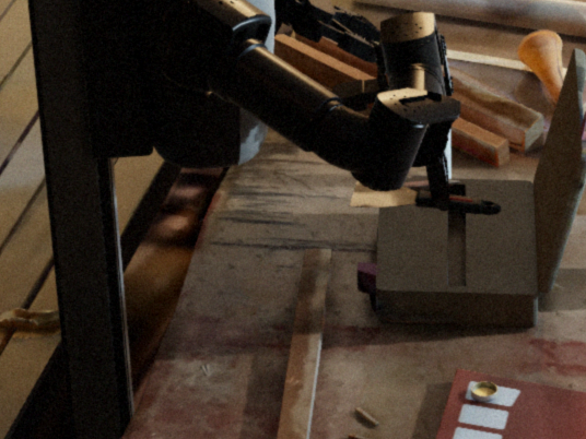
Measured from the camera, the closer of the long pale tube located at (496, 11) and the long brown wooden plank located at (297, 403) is the long brown wooden plank.
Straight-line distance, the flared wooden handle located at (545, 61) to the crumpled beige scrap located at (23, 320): 0.98 m.
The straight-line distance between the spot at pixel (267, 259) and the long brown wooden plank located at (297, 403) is 0.43 m.
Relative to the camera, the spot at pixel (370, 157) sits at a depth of 3.77 m.
